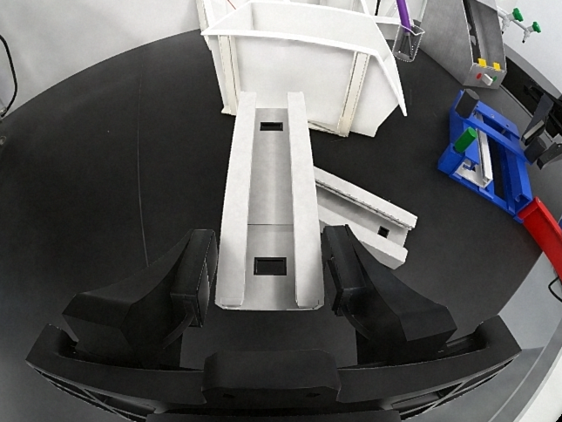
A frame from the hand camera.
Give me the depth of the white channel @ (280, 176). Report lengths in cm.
Around 15.6 centimetres
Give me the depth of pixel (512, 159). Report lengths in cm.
Around 23.5 centimetres
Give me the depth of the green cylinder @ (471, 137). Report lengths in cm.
Around 20.0 centimetres
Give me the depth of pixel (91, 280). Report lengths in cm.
Around 18.4 centimetres
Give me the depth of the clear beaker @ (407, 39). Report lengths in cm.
Around 35.7 centimetres
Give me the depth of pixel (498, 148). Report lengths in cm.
Around 28.6 centimetres
